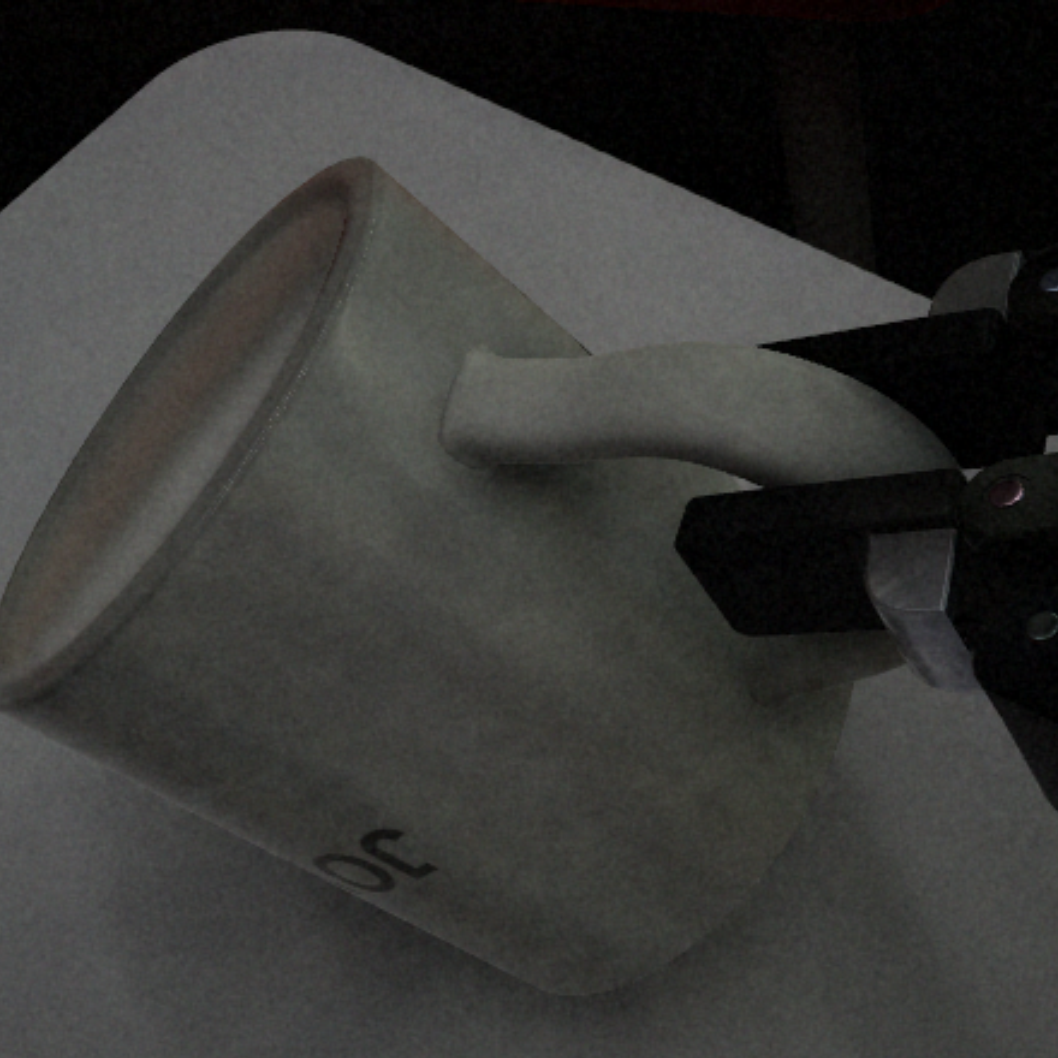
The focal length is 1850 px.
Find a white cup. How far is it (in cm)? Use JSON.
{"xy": [366, 611], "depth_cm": 24.3}
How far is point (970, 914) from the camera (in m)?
0.32
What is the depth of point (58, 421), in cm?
42.8
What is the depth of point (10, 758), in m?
0.38
